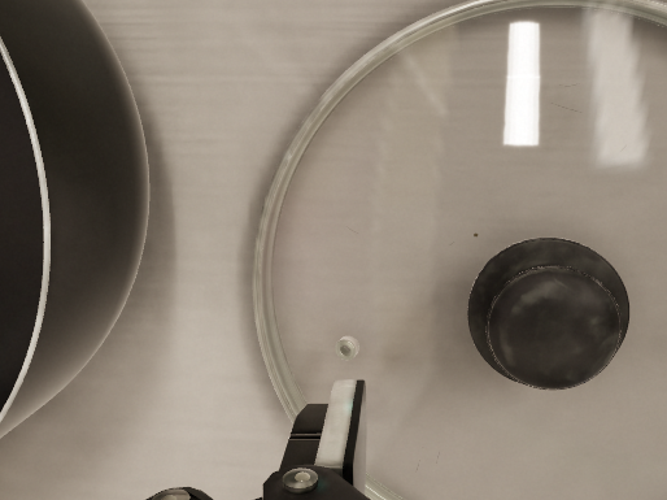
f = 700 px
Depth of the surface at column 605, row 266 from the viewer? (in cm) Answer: 25.7 centimeters
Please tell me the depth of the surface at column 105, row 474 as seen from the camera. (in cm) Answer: 35.6 centimeters
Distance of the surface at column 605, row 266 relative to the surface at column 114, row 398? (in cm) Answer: 23.4 centimeters
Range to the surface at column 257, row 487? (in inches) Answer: 13.5 inches
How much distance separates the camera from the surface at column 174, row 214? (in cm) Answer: 32.1 centimeters
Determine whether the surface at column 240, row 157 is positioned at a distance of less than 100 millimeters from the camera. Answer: no
